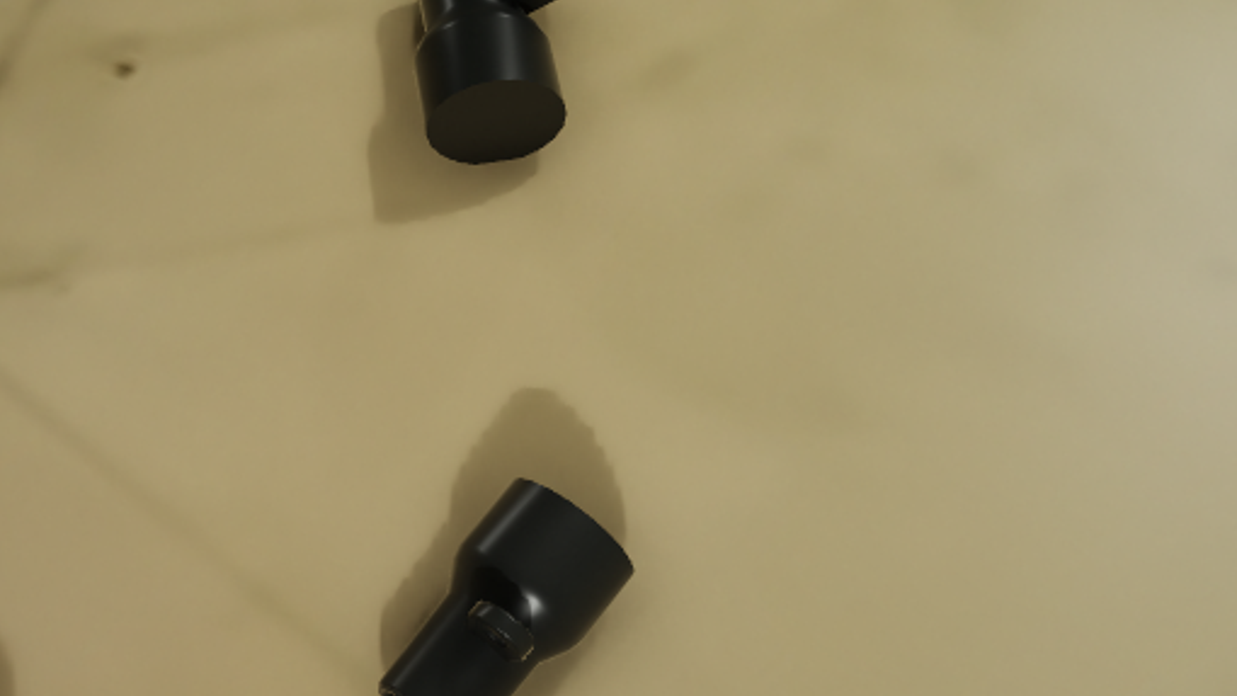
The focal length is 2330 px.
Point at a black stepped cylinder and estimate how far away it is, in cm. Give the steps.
Location: (464, 8)
Opposite edges: (419, 43), (549, 43)
Span in the image = 549 - 419 = 130 px
Actual span ≈ 2.4 cm
Depth = focal length · actual span / span in the image = 2330 · 2.4 / 130 = 43.0 cm
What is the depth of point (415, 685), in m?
0.375
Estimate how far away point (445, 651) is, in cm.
37.8
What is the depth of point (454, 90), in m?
0.423
